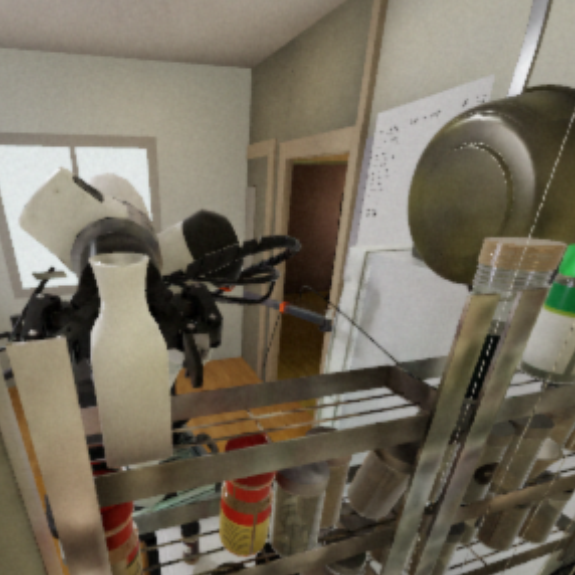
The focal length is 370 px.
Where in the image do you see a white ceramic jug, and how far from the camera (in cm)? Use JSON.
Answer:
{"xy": [131, 372], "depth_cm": 20.2}

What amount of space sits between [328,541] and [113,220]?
0.372 meters

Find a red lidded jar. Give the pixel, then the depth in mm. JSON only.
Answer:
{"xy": [236, 535], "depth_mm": 276}

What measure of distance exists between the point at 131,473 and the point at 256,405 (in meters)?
0.146

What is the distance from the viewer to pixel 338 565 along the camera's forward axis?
12.54 inches

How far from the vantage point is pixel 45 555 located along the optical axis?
0.544ft

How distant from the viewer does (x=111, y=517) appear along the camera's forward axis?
0.196m

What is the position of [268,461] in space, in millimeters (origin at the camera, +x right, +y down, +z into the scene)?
(-15, 121, 238)

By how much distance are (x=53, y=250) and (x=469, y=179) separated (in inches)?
20.88

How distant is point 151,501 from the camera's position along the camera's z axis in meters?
1.003

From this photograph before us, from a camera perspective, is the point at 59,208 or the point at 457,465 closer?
the point at 59,208

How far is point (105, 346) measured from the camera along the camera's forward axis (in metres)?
0.194

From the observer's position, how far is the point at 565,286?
1.342ft

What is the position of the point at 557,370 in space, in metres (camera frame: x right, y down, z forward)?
(0.253, 0.091, 0.413)

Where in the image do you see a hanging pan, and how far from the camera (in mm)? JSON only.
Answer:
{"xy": [457, 167], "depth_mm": 612}

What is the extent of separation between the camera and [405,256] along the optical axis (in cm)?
108.5

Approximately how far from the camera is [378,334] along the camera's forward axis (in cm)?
108.7

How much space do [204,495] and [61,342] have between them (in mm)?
1199
